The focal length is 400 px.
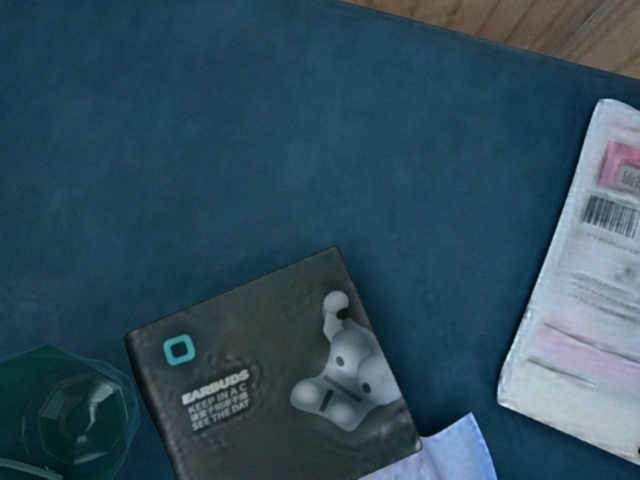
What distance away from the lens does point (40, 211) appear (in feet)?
0.889

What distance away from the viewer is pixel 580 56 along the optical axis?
67.5 cm

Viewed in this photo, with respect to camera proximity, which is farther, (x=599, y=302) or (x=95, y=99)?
(x=95, y=99)

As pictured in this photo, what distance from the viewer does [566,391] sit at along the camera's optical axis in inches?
9.87

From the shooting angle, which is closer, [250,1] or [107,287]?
[107,287]

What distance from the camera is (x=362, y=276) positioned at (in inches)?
10.68

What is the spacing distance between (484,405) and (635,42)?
1.989 ft

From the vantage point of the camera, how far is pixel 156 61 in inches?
11.58

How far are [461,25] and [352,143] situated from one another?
1.259 feet

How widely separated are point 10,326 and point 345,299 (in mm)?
223

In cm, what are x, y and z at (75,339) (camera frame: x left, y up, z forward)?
(15.7, -6.4, 25.7)

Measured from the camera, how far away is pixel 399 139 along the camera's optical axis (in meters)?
0.290

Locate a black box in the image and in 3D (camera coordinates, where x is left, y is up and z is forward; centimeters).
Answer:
[239, 352], at (3.7, -5.1, 18.3)

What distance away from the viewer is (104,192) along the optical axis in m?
0.275

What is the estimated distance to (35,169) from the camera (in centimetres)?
27.6

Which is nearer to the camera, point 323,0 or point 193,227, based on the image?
point 193,227

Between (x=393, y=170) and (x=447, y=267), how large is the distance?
78mm

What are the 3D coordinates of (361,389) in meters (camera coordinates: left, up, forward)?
(-0.019, -0.068, 0.182)
